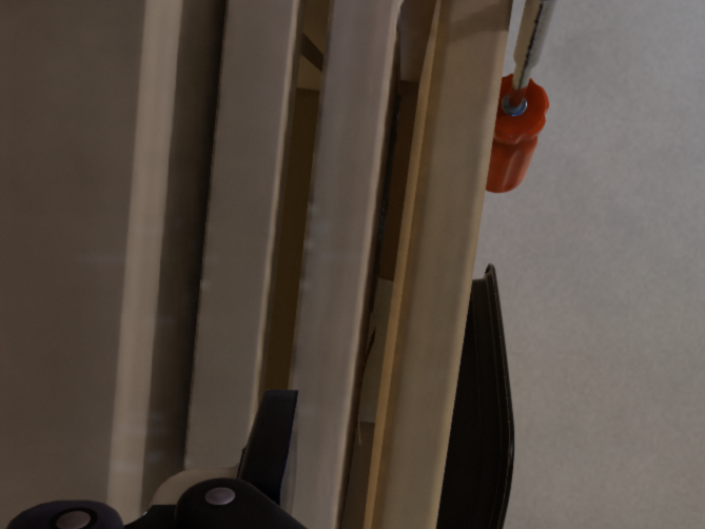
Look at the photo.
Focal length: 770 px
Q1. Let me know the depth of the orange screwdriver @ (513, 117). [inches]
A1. Around 12.5 inches.

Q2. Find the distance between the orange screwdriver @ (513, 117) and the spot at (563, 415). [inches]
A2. I'd say 22.0 inches.

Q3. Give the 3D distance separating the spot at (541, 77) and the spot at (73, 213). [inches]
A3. The distance is about 24.7 inches.

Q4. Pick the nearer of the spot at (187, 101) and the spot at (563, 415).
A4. the spot at (187, 101)

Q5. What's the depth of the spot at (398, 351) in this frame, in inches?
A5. Roughly 10.1 inches from the viewpoint.

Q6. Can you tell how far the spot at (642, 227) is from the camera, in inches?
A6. Close to 30.8 inches.

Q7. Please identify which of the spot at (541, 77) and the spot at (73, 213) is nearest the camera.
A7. Should be the spot at (73, 213).

